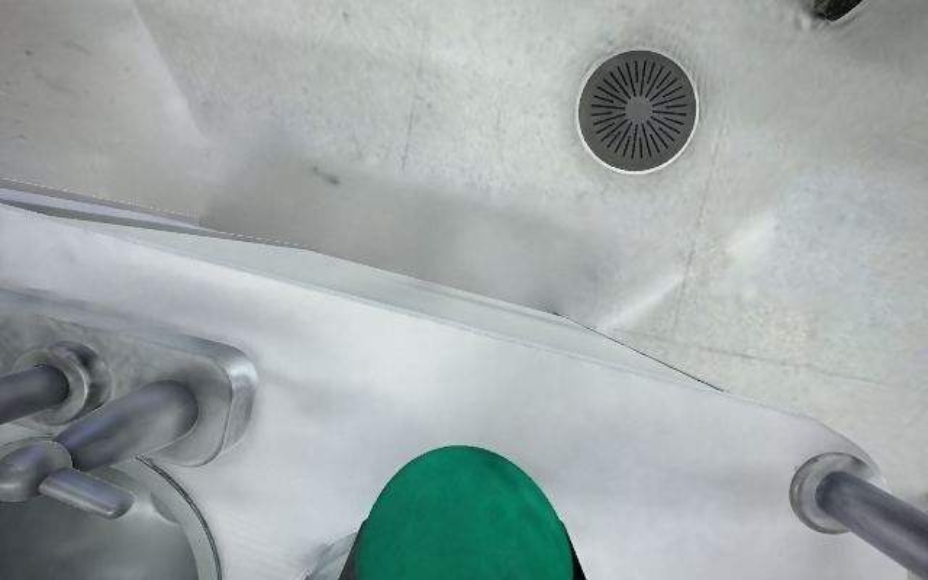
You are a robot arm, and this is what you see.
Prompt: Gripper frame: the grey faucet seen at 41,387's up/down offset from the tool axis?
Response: Offset is 4.5 cm up.

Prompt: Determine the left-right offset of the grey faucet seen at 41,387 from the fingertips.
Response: 18.0 cm to the left.

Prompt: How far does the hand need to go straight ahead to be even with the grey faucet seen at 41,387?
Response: 2.3 cm or so.

